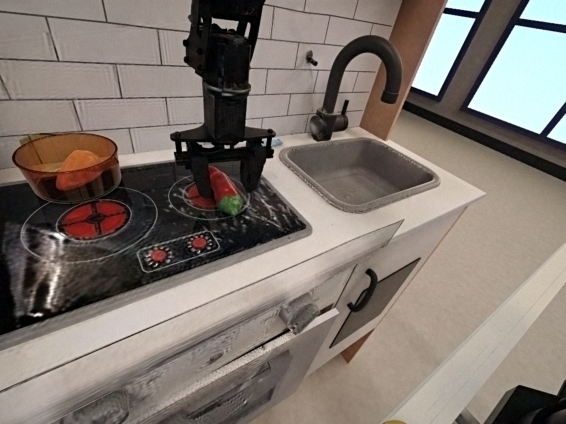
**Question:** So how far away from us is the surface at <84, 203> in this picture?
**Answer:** Depth: 26.8 cm.

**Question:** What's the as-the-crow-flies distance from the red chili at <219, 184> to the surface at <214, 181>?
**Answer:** Around 1.2 cm.

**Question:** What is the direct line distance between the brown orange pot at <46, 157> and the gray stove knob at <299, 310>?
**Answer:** Best guess: 31.5 cm.

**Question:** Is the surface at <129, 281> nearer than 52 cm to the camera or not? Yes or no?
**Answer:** Yes

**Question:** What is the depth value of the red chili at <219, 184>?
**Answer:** Its depth is about 29.3 cm.

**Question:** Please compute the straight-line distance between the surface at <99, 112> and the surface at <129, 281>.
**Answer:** Roughly 22.3 cm in a straight line.

